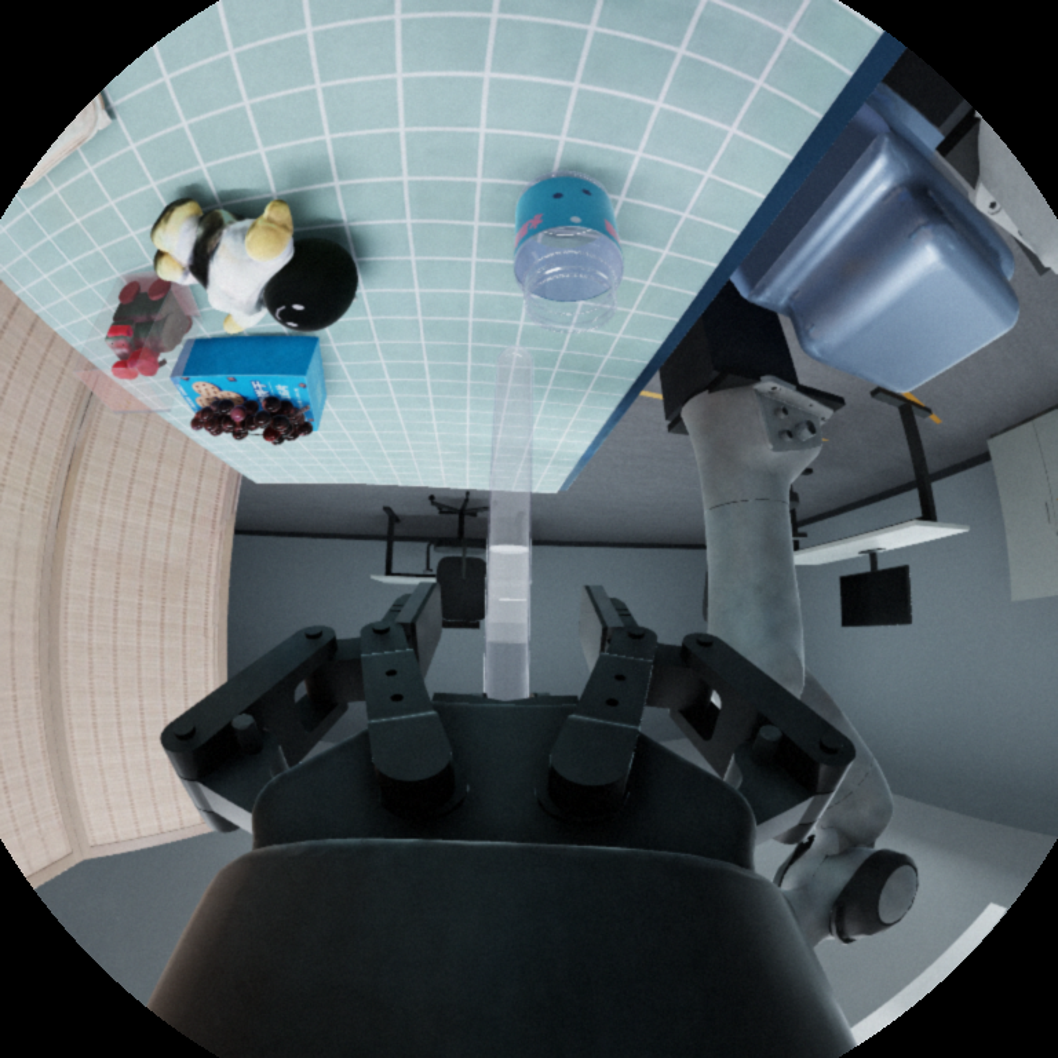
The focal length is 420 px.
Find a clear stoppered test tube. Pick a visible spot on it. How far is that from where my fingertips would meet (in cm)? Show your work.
Where the fingertips would meet: at (510, 612), depth ≈ 15.1 cm
Clear stoppered test tube: at (507, 543), depth ≈ 16.8 cm
Forward = object depth - fingertip depth = 16.8 - 15.1 = 1.7 cm
Right of the fingertips ≈ -0.2 cm
Down from the fingertips ≈ -2.4 cm
Total distance = √(forward² + right² + down²) = √(1.7² + (-0.2)² + (-2.4)²) = 2.9 cm
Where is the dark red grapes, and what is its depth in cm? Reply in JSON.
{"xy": [207, 418], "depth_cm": 35.8}
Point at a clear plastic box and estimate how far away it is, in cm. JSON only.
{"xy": [137, 374], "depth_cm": 21.2}
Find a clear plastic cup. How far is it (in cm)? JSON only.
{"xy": [575, 255], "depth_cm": 18.7}
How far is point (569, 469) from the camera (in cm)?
77.3
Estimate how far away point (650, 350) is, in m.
0.399
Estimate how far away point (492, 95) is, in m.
0.145
